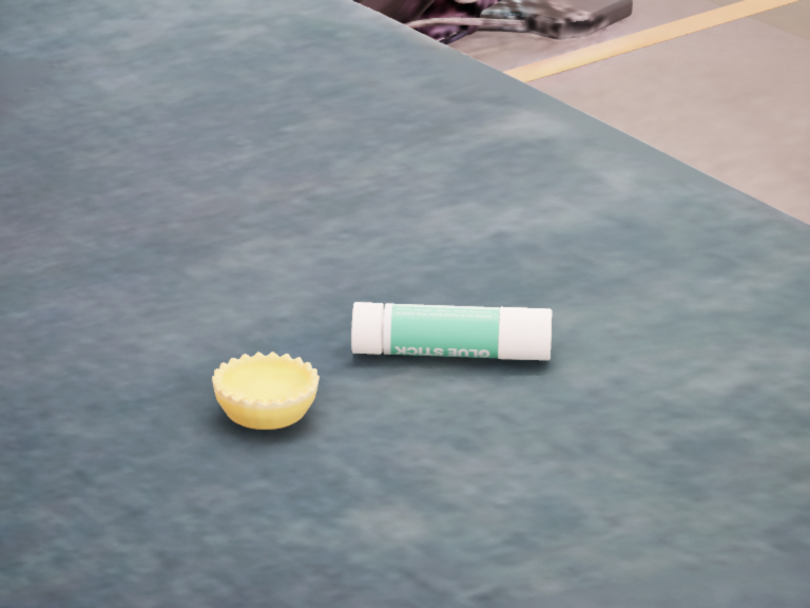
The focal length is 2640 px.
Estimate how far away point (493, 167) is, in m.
1.432
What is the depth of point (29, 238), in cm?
134.2
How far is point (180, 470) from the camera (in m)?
1.134
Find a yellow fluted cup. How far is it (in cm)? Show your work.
Position in the image: (257, 382)
Endpoints: (214, 391), (316, 391)
Size in pixels = 316 − 214 = 102 px
Physical size ≈ 4.5 cm
Distance from the camera = focal length × physical size / size in pixels = 2640 × 4.5 / 102 = 116.5 cm
